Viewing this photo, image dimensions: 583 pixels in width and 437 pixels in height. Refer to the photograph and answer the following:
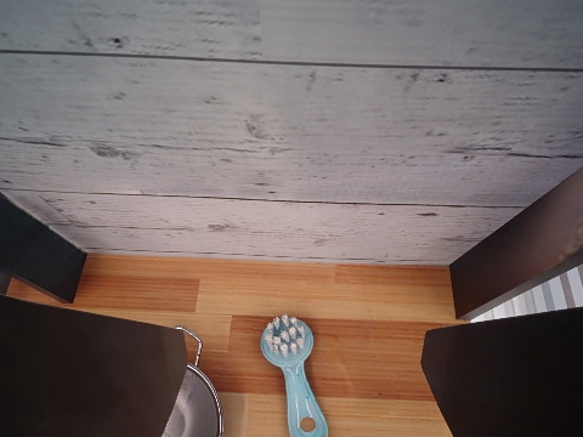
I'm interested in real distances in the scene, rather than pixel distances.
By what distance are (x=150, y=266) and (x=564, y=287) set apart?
14.14 inches

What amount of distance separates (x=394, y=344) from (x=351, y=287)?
0.056 meters

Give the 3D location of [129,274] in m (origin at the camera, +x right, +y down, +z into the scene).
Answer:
(-0.140, 0.049, 0.327)

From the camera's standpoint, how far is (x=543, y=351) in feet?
0.182

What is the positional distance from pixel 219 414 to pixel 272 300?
95 mm

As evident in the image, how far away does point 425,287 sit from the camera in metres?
0.327

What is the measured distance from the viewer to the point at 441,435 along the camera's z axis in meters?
0.282

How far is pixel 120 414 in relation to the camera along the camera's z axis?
0.213 feet

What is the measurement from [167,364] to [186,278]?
24.9cm

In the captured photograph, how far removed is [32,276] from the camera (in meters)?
0.266

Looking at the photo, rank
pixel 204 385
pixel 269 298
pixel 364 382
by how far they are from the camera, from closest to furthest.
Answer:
pixel 204 385 → pixel 364 382 → pixel 269 298

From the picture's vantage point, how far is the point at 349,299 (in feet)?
1.056

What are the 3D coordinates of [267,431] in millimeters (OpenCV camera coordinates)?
(-18, 158, 281)

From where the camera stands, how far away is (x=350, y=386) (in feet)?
0.966

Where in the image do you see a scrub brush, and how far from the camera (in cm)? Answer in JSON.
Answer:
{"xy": [284, 351], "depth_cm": 27.6}

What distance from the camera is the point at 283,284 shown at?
1.069 feet

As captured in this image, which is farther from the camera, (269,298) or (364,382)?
(269,298)

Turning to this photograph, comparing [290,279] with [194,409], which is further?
[290,279]
